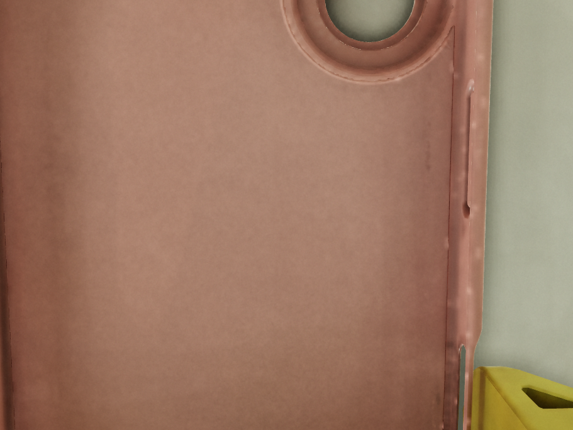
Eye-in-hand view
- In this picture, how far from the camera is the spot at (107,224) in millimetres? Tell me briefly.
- The spot at (107,224) sits about 107 mm away.
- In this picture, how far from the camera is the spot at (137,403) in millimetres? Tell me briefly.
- The spot at (137,403) sits about 109 mm away.
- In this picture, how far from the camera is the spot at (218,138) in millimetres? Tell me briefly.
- The spot at (218,138) sits about 106 mm away.
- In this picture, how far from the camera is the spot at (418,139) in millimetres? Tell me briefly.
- The spot at (418,139) sits about 107 mm away.
